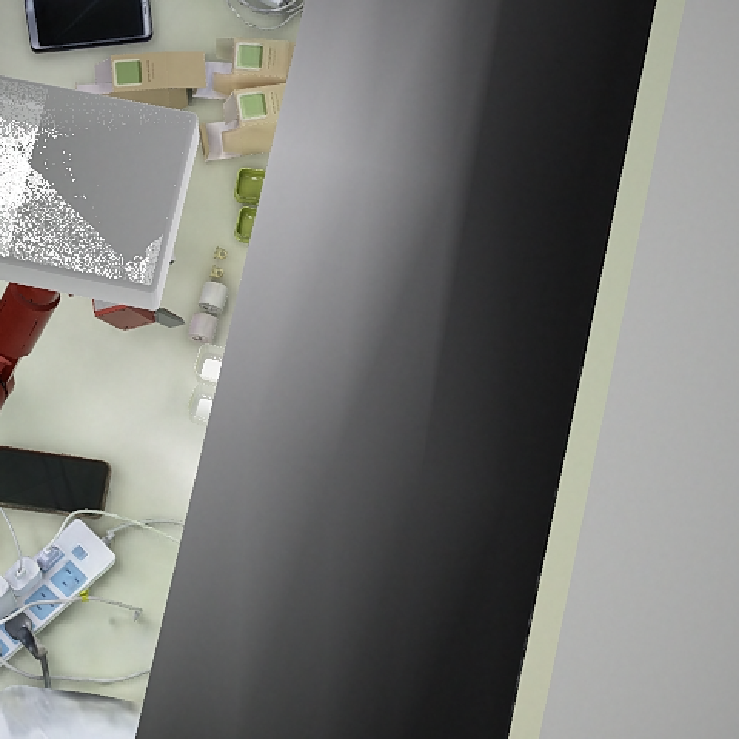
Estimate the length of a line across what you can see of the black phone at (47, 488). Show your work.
True span ~ 7.4 cm
Edges: (44, 512), (52, 452)
Span in the image = sqrt((52 - 44)**2 + (512 - 452)**2) = 61 px
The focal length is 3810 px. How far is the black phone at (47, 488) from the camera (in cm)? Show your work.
Distance = focal length * true span / span in the image = 3810 * 7.4 / 61 = 462.2 cm
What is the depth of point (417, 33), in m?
2.56
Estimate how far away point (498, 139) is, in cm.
253.7
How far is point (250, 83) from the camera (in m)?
4.72
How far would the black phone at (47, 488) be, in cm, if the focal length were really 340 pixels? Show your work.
Distance = focal length * true span / span in the image = 340 * 7.4 / 61 = 41.2 cm
